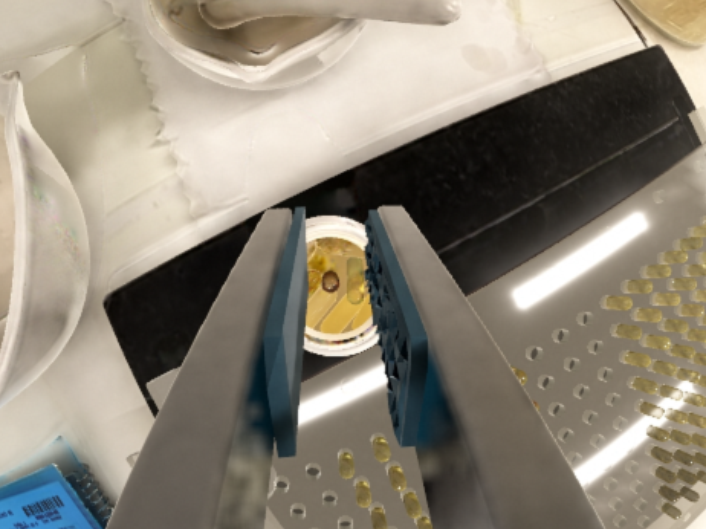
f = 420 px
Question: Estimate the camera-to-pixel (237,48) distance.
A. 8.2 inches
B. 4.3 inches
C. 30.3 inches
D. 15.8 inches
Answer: A.

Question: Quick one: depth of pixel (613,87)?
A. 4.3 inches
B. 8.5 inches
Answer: B.

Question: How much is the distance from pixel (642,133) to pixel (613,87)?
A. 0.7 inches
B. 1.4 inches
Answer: B.

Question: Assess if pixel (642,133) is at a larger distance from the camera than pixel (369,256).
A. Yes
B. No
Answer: A.

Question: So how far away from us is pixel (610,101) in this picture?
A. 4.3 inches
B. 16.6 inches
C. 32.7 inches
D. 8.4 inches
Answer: D.

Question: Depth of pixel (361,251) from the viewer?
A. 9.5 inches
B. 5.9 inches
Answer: B.

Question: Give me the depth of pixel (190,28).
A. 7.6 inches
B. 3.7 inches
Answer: A.

